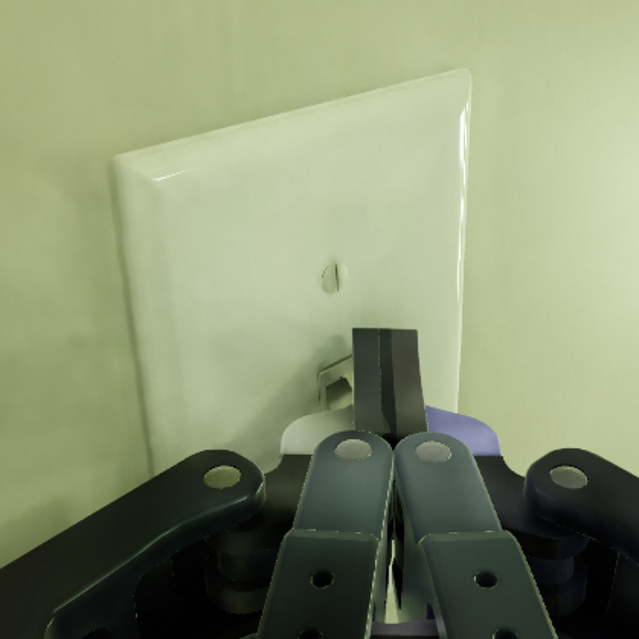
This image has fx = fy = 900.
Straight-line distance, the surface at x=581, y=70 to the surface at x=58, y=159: 13.5 cm.
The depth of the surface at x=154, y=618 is 13.1 cm.
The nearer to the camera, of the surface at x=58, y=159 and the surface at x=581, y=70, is the surface at x=58, y=159.
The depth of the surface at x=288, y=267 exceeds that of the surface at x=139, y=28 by 3.0 cm.
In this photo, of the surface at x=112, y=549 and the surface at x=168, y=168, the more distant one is the surface at x=168, y=168.
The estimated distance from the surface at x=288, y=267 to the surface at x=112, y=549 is 6.3 cm.
